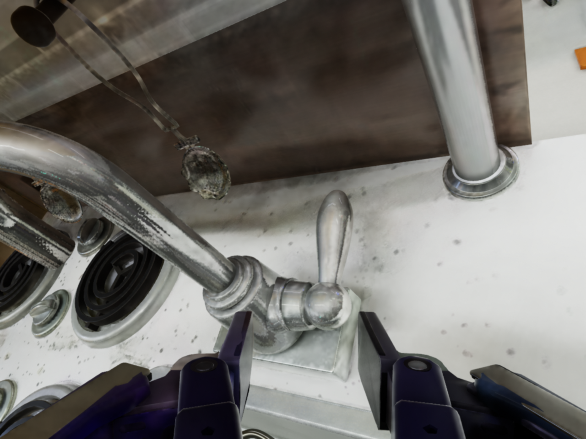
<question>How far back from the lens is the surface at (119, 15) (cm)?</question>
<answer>roughly 21.1 centimetres</answer>
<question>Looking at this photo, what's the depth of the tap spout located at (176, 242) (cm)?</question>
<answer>roughly 16.8 centimetres</answer>
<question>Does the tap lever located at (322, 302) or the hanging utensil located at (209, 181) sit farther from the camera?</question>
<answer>the hanging utensil</answer>
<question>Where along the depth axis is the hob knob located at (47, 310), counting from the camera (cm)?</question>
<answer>roughly 39.4 centimetres</answer>
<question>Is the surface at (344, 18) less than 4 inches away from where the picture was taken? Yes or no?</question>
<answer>no</answer>
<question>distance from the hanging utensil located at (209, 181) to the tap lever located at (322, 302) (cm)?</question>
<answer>roughly 13.0 centimetres</answer>
